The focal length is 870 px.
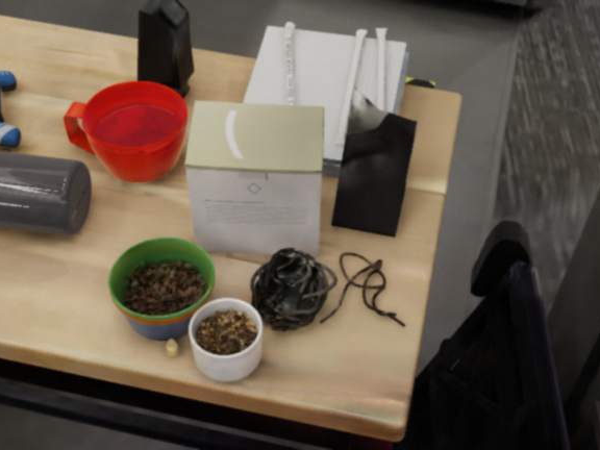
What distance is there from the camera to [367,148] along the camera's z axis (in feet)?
3.693

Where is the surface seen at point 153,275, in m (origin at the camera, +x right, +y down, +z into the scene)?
(-0.173, 0.060, 1.043)

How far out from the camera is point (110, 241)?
3.681ft

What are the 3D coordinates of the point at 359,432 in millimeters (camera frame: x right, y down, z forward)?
(67, 233, 981)

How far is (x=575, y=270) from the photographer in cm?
166.6

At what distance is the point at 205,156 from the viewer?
39.74 inches

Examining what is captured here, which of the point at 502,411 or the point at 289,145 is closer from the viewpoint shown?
the point at 289,145

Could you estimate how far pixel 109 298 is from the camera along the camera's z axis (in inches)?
41.78

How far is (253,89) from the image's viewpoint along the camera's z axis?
1258mm

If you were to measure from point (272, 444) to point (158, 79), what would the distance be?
0.754 m

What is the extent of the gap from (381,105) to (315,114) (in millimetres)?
191

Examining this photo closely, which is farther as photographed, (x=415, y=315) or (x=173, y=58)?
(x=173, y=58)

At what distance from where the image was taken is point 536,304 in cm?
136.7

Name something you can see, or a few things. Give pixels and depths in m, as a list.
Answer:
- black pouch [367, 184]: 1.129 m
- black power adapter [288, 278]: 1.023 m
- green bowl [180, 250]: 1.052 m
- box [247, 205]: 1.046 m
- red bowl [122, 117]: 1.220 m

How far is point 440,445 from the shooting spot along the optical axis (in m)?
1.502

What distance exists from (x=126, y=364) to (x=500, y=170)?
1.889 m

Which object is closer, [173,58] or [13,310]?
[13,310]

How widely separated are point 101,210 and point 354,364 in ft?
1.309
